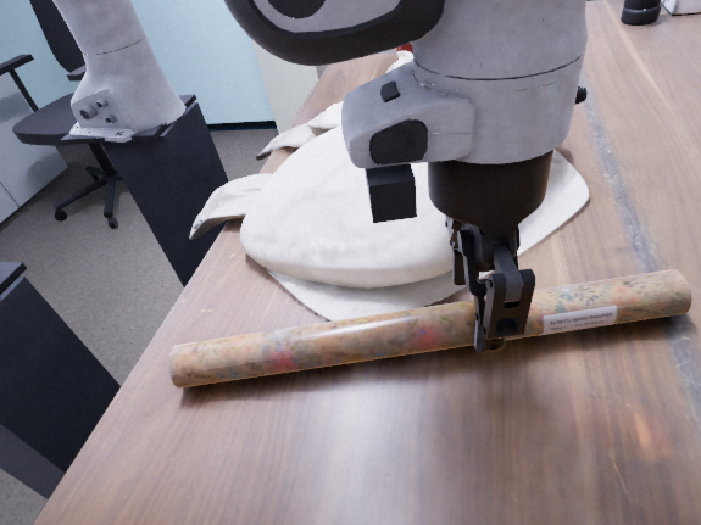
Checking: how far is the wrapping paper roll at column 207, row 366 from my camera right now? 39.4 cm.
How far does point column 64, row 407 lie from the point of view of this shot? 65.1 cm.
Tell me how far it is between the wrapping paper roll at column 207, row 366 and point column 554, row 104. 32.2 cm.
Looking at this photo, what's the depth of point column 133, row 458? 37.8 cm.
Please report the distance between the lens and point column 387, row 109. 24.8 cm.
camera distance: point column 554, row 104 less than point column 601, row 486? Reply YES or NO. YES.
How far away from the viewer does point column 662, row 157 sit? 55.9 cm.
